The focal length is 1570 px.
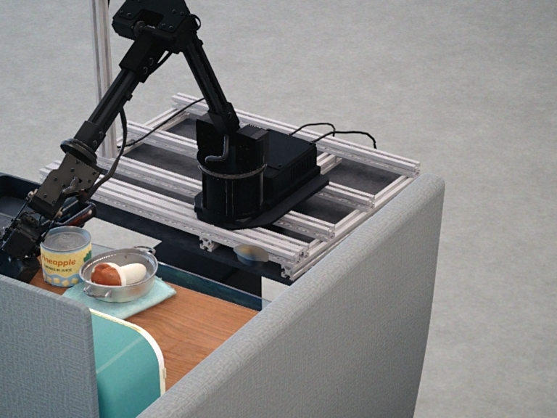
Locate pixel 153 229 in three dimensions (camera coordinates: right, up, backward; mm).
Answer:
(-181, -30, -2261)

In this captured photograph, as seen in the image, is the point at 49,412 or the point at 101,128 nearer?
the point at 49,412

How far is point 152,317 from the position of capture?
198.5 centimetres

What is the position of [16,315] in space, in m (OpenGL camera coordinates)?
(-0.267, -0.108, -1.592)

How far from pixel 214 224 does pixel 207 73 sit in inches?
9.36

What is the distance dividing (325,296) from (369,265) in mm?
98

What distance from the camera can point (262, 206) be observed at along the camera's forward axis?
2199 millimetres

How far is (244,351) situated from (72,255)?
0.55 meters

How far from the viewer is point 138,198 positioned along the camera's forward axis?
226.2cm

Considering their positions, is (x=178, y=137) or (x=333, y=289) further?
(x=178, y=137)

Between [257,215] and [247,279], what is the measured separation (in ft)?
1.25

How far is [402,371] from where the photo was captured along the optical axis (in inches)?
75.83

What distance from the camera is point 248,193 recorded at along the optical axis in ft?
7.10

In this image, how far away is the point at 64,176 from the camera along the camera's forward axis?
186.2 cm

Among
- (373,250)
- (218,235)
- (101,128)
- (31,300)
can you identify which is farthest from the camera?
(218,235)

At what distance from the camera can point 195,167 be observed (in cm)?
243.6

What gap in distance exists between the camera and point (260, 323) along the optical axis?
1.57 m

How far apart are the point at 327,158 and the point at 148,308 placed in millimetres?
520

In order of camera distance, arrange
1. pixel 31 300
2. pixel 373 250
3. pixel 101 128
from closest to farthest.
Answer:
pixel 31 300 → pixel 373 250 → pixel 101 128

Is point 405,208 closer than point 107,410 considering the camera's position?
No

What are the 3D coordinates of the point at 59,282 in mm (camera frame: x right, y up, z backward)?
(-286, -96, -2046)

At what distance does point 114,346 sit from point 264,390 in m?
0.17

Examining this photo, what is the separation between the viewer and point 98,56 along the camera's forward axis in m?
2.31
